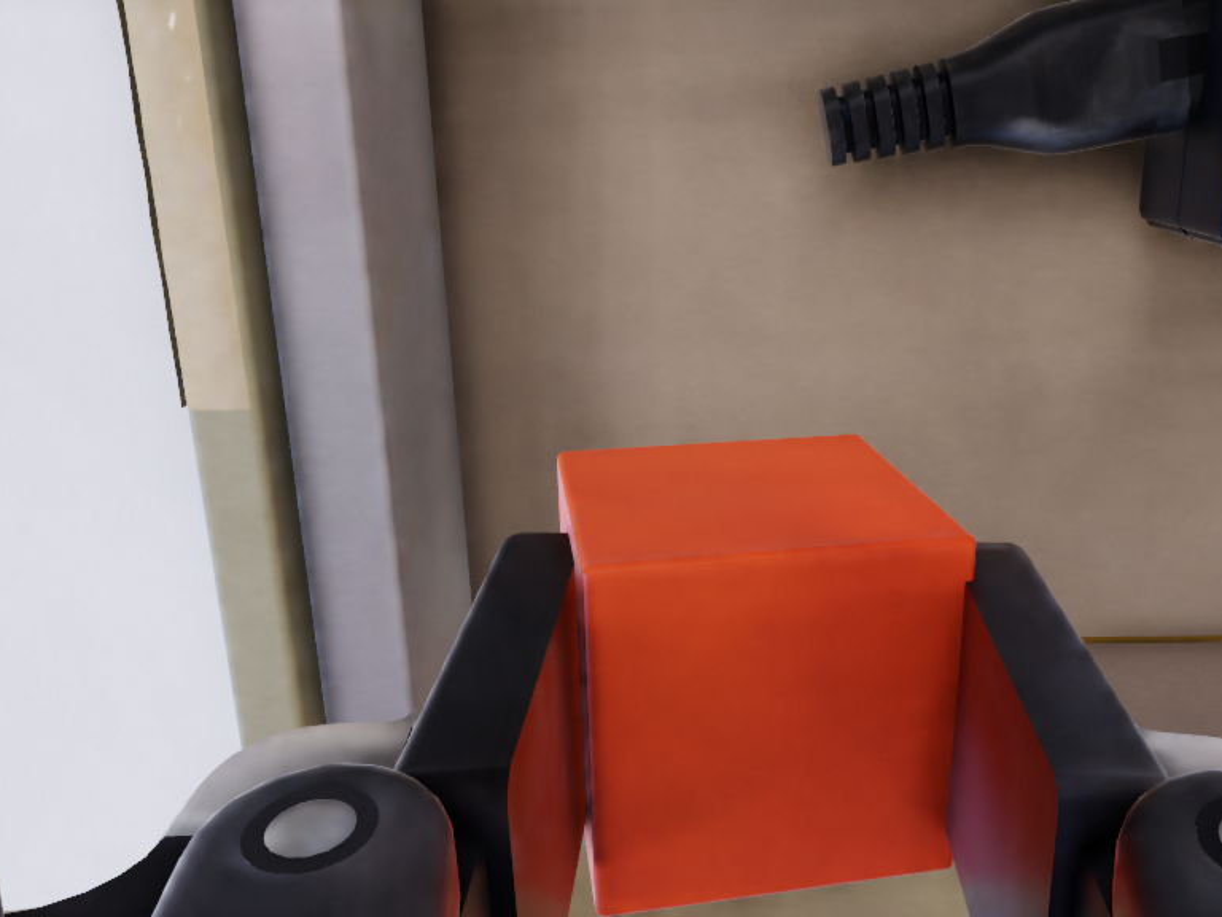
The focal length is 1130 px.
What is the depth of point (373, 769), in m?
0.055
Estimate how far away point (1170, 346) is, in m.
0.169
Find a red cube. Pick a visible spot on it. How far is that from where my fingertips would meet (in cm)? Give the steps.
Where the fingertips would meet: pixel (758, 637), depth ≈ 9.8 cm
Red cube: pixel (747, 702), depth ≈ 8.4 cm
Ahead = object depth - fingertip depth = 8.4 - 9.8 = -1.4 cm
Right of the fingertips ≈ -0.1 cm
Down from the fingertips ≈ 0.3 cm
Total distance = sqrt(ahead^2 + right^2 + down^2) = sqrt((-1.4)^2 + (-0.1)^2 + 0.3^2) = 1.4 cm
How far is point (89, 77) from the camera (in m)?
0.160
